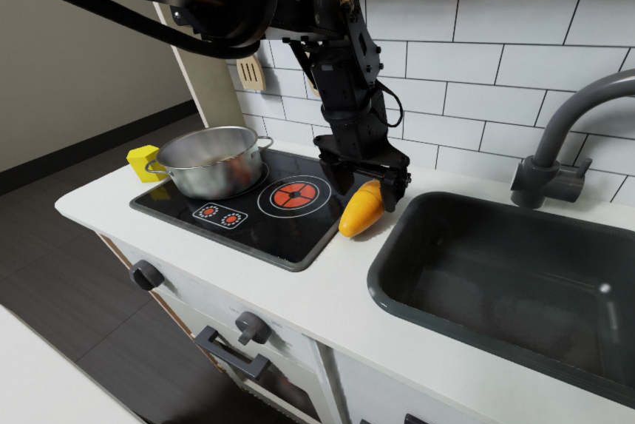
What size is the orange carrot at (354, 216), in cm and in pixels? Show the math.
Physical size ≈ 5.1 cm
Edges: (340, 232), (375, 196)
Size in the image = √((375 - 340)² + (232 - 196)²) = 50 px
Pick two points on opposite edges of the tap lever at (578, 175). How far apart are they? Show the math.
Physical size ≈ 4.7 cm
Edges: (568, 202), (586, 157)
Size in the image = √((586 - 568)² + (202 - 157)²) = 48 px
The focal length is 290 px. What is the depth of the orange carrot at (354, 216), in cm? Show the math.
Distance from the camera = focal length × physical size / size in the image = 290 × 5.1 / 50 = 29.6 cm
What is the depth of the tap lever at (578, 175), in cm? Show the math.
Distance from the camera = focal length × physical size / size in the image = 290 × 4.7 / 48 = 28.4 cm
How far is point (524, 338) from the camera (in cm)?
27.4
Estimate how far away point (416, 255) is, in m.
0.349
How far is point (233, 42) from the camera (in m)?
0.117
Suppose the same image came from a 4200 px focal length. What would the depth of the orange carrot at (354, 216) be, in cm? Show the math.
Distance from the camera = focal length × physical size / size in the image = 4200 × 5.1 / 50 = 428.4 cm
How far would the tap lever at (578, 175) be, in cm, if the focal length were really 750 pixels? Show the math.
Distance from the camera = focal length × physical size / size in the image = 750 × 4.7 / 48 = 73.4 cm
